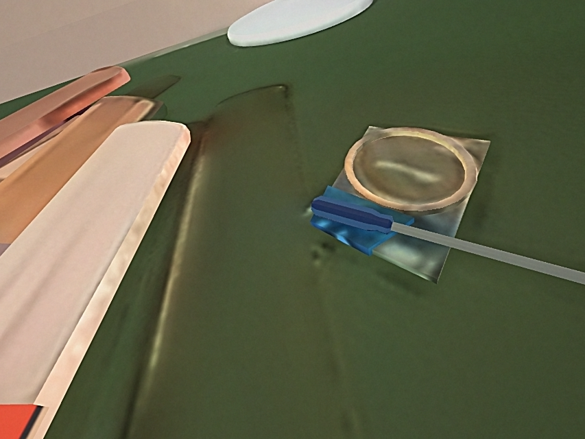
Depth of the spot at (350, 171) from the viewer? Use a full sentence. The picture puts the spot at (350, 171) at a depth of 23.8cm.
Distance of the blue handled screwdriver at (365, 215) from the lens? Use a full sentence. The estimated depth of the blue handled screwdriver at (365, 215) from the camera is 18.4cm.
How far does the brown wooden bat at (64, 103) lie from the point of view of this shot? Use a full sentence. Relative to the camera, the brown wooden bat at (64, 103) sits at a depth of 49.5cm.
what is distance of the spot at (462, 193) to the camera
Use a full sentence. From where the picture was taken, the spot at (462, 193) is about 18.9cm away.
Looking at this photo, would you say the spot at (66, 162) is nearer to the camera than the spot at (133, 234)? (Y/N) N
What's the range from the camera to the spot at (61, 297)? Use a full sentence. The distance from the camera to the spot at (61, 297) comes out to 20.8cm.
